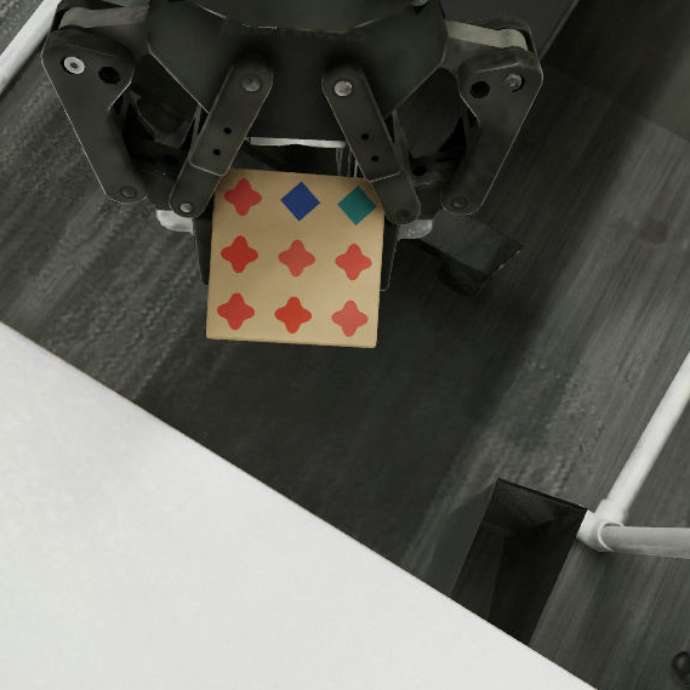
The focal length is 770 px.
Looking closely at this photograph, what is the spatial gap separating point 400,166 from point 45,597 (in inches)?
6.75

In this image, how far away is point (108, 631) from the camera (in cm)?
23.5

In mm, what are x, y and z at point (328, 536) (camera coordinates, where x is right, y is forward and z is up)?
(-5, 246, -61)

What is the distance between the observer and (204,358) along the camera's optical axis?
3.675 ft

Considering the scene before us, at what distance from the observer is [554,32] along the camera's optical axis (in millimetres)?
1085

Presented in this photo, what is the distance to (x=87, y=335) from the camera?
111.9cm

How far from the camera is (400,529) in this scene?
1.072 metres

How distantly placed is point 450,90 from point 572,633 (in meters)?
0.856

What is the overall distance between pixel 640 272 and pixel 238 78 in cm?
110.4

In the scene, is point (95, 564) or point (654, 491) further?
point (654, 491)

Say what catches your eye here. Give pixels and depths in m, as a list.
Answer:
- cube (320, 251): 0.258 m

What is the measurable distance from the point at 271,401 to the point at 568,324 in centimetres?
46.6

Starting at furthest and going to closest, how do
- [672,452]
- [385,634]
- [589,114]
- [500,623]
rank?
[589,114]
[672,452]
[500,623]
[385,634]

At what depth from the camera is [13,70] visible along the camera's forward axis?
119.8cm

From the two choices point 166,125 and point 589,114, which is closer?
point 166,125

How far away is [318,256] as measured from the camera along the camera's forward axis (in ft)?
0.846

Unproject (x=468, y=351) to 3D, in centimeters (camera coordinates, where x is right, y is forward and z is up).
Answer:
(18.5, 114.6, -0.9)

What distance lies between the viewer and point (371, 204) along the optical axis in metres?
0.258
